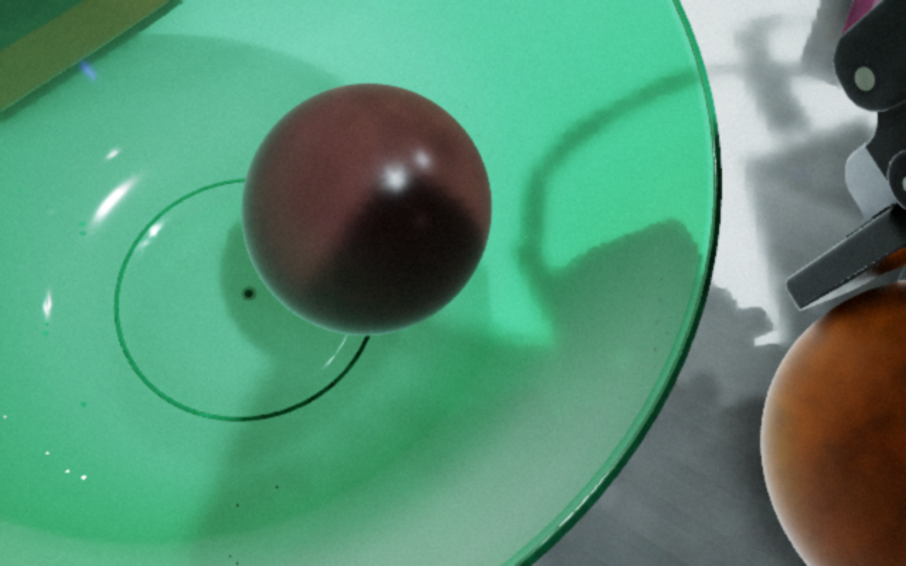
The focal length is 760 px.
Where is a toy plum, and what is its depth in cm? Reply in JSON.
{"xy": [375, 194], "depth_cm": 13.7}
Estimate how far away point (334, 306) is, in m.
0.145
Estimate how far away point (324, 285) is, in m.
0.142
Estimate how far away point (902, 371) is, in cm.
13.1
